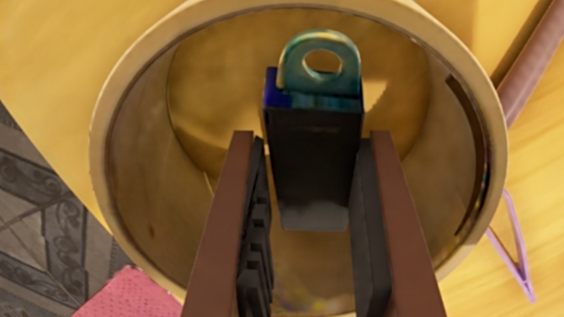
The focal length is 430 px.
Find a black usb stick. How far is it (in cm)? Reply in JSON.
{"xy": [315, 128], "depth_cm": 8.0}
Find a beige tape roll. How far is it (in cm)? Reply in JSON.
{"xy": [170, 209], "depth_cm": 11.2}
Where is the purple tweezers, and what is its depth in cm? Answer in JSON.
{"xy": [521, 274], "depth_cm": 16.0}
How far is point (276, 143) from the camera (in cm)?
8.4
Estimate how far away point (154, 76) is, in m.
0.103
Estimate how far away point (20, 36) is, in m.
0.119
